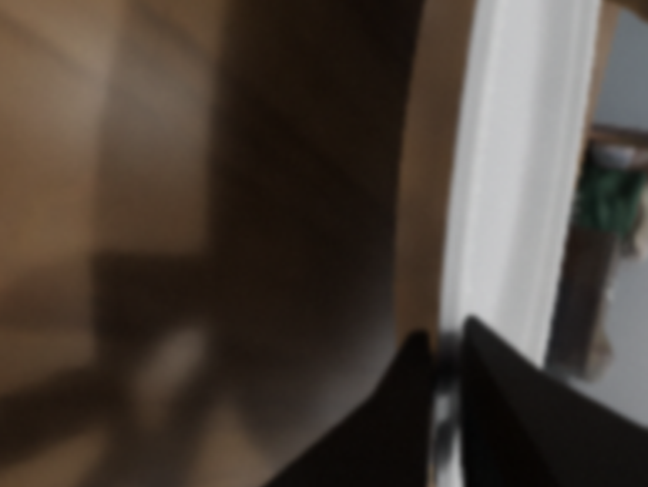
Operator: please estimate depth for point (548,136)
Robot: Measured from the camera, point (548,136) is 11.4 inches away.
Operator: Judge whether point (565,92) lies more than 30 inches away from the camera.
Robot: no
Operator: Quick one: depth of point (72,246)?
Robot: Along the camera's viewing axis, point (72,246) is 4.5 inches out.
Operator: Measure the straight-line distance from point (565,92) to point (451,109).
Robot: The distance of point (565,92) from point (451,109) is about 7.6 inches.
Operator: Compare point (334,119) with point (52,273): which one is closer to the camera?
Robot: Of the two, point (334,119) and point (52,273), the one nearest the camera is point (52,273).
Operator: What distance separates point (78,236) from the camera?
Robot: The depth at point (78,236) is 4.6 inches.
